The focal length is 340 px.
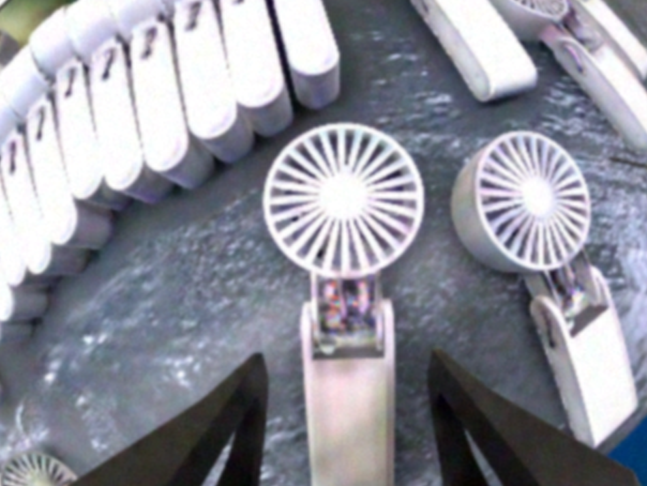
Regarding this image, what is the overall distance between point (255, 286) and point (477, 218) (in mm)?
110

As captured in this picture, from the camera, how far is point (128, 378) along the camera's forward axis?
0.166 metres

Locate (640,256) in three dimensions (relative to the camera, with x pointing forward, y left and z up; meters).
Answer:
(0.157, -0.206, -0.001)

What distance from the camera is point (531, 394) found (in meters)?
0.148

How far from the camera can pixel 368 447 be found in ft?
0.416

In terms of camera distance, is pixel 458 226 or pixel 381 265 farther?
pixel 458 226

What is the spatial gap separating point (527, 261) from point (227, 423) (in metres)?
0.131

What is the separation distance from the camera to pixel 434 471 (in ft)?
0.475

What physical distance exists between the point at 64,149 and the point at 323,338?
0.176m

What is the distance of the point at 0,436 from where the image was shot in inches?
6.46

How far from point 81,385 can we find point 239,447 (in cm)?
15.4

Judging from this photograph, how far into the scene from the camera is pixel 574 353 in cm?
12.4

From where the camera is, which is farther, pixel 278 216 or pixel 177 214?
pixel 177 214

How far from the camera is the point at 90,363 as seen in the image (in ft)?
0.556

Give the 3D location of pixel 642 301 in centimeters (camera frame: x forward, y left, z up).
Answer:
(15.1, -20.5, -3.0)

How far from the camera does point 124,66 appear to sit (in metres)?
0.155

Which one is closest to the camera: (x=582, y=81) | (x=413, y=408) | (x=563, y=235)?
(x=563, y=235)
